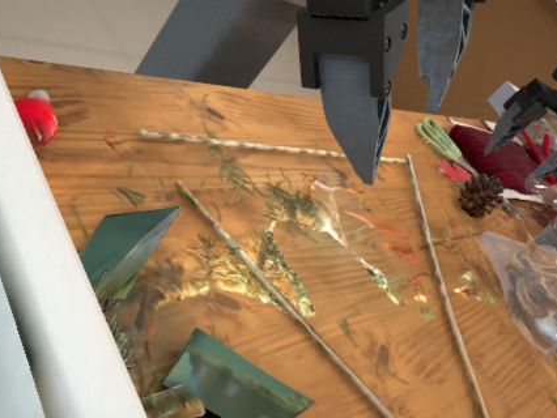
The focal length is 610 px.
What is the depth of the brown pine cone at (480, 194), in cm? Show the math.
True size ≈ 6.1 cm
Endpoints: (465, 210), (497, 178)
Size in pixels = √((497 - 465)² + (210 - 178)²) = 45 px
Distance = focal length × true size / size in pixels = 610 × 6.1 / 45 = 82.7 cm
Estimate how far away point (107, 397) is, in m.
0.133
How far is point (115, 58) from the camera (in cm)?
213.6
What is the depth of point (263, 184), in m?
0.564
